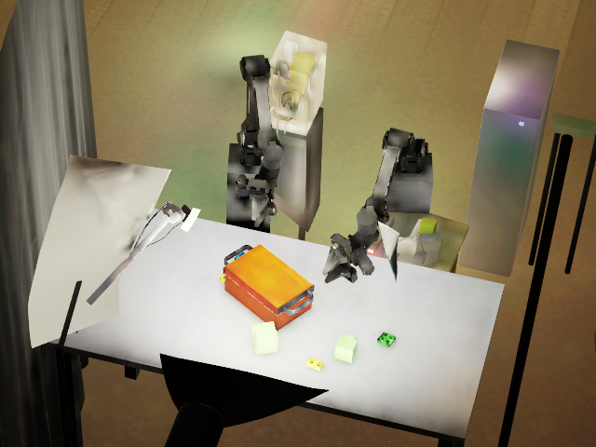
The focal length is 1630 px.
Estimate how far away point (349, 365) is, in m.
4.479
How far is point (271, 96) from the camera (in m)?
5.140
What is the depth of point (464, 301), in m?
4.676
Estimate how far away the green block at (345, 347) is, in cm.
449.9
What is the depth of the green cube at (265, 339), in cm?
466.5
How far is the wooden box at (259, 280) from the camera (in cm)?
471.8
